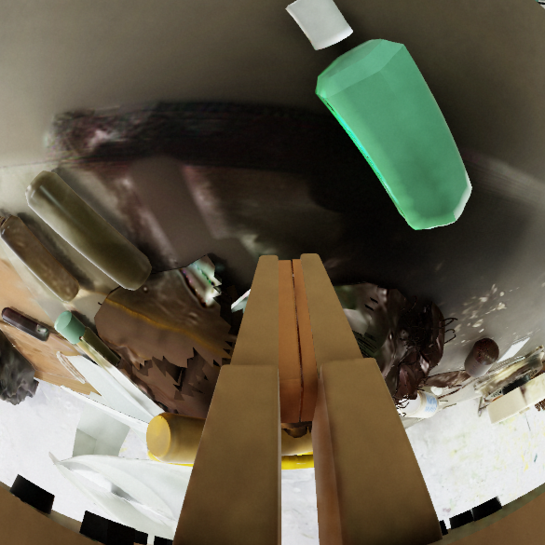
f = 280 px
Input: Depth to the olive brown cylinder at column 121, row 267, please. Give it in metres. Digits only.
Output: 0.089
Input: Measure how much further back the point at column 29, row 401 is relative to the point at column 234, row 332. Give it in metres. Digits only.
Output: 0.214
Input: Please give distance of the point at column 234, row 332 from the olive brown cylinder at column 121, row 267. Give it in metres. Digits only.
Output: 0.048
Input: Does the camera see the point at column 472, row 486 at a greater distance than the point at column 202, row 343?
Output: yes
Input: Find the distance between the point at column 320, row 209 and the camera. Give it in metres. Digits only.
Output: 0.089
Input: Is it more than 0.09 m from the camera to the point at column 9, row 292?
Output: yes
